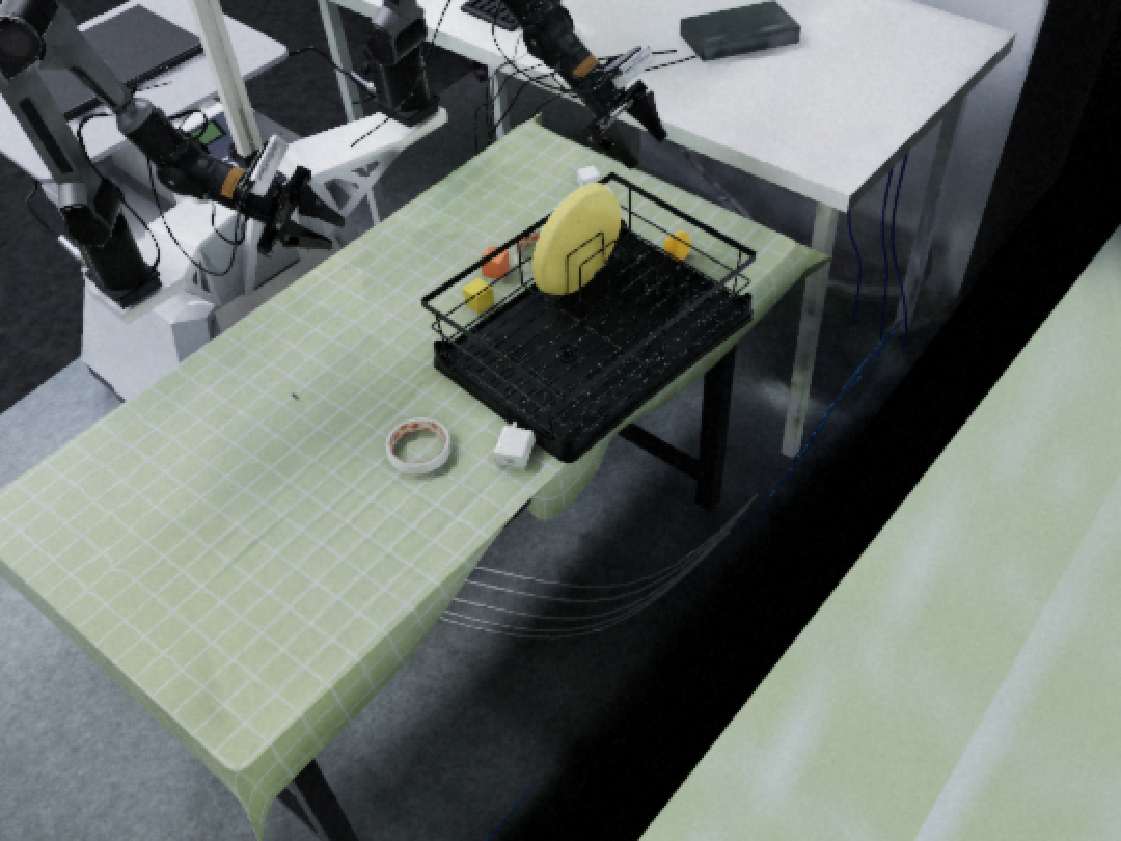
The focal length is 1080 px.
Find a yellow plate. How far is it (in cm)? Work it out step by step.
Pixel: (549, 258)
Opposite edges: (550, 293), (604, 185)
Size in the image = √((604 - 550)² + (293 - 185)²) = 121 px
Physical size ≈ 17.8 cm
Depth = focal length × physical size / size in the image = 1080 × 17.8 / 121 = 158.9 cm
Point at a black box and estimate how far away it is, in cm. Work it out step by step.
Pixel: (721, 30)
Opposite edges: (686, 41), (794, 19)
Size in the image = √((794 - 686)² + (41 - 19)²) = 110 px
Physical size ≈ 20.5 cm
Depth = focal length × physical size / size in the image = 1080 × 20.5 / 110 = 201.3 cm
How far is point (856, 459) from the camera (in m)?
2.34
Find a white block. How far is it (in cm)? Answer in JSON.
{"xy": [511, 455], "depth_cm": 148.4}
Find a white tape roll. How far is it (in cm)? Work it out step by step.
Pixel: (424, 466)
Opposite edges: (386, 445), (450, 445)
Size in the image = 450 - 386 = 64 px
Physical size ≈ 9.3 cm
Depth = focal length × physical size / size in the image = 1080 × 9.3 / 64 = 156.9 cm
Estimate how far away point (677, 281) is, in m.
1.70
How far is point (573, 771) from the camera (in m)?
1.93
